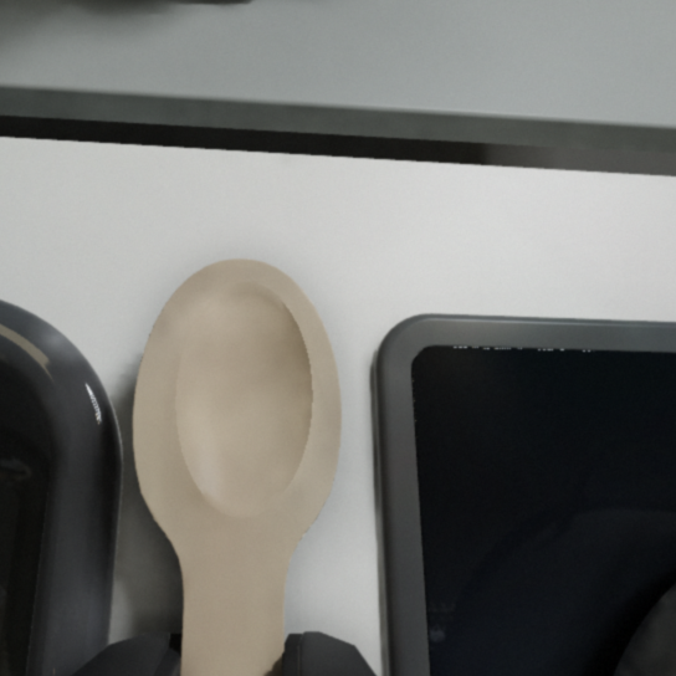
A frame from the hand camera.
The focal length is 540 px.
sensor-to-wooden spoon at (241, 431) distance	9.3 cm
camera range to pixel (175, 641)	8.5 cm
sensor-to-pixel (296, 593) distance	10.6 cm
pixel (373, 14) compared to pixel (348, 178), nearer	pixel (348, 178)
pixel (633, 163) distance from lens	87.1 cm
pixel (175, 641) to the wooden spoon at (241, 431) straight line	3.4 cm
